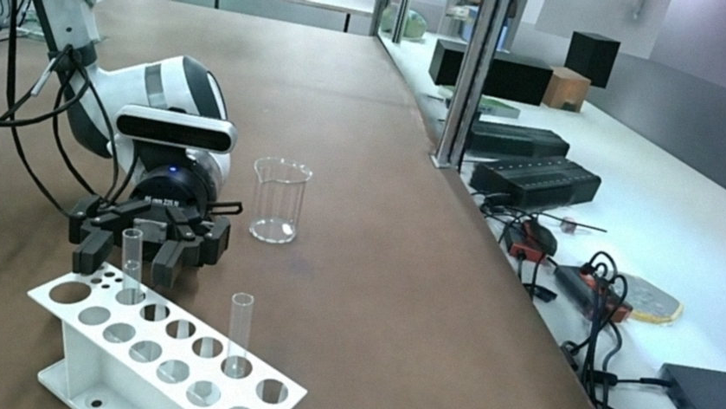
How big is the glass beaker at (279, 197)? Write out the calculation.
Physical size ≈ 11.8 cm
Opposite edges: (276, 242), (283, 158)
Size in pixels = √((283 − 276)² + (242 − 158)²) = 84 px
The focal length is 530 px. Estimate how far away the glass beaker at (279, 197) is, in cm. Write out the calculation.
Distance = focal length × physical size ÷ size in pixels = 530 × 11.8 ÷ 84 = 74.5 cm
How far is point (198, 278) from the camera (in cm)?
63.0
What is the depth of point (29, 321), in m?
0.52
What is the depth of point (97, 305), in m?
0.41
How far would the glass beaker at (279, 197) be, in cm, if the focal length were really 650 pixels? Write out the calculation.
Distance = focal length × physical size ÷ size in pixels = 650 × 11.8 ÷ 84 = 91.3 cm
